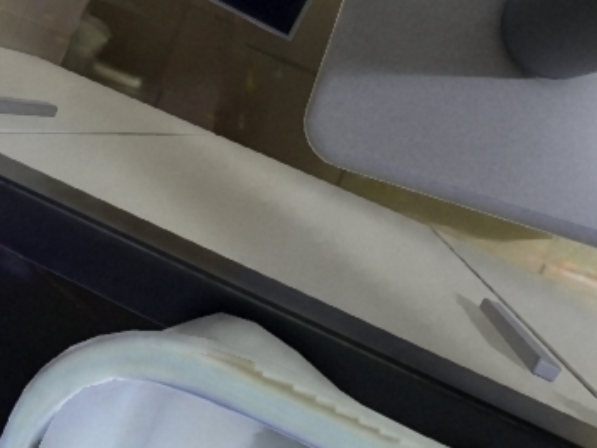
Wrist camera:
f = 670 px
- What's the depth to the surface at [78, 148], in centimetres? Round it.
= 40
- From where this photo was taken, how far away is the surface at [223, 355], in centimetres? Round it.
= 15
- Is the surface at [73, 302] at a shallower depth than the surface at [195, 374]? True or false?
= false
